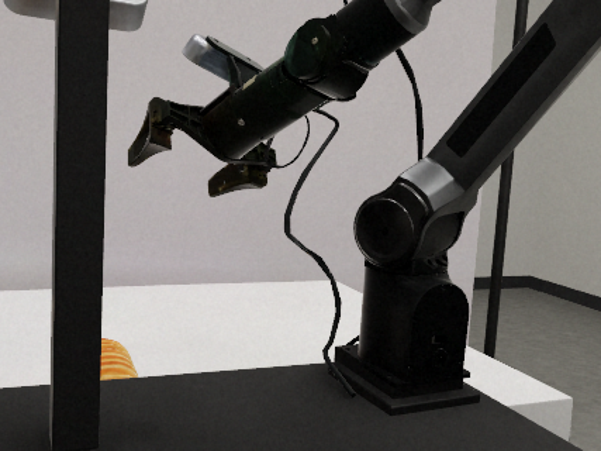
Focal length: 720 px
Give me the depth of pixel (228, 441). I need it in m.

0.508 metres.

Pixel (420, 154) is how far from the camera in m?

Somewhere near 0.652 metres.

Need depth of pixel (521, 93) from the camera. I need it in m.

The depth is 0.538 metres.

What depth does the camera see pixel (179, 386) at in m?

About 0.610 metres.

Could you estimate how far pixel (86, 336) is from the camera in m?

0.471 metres.

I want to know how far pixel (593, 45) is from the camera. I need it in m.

The camera is 0.513 metres from pixel (593, 45).

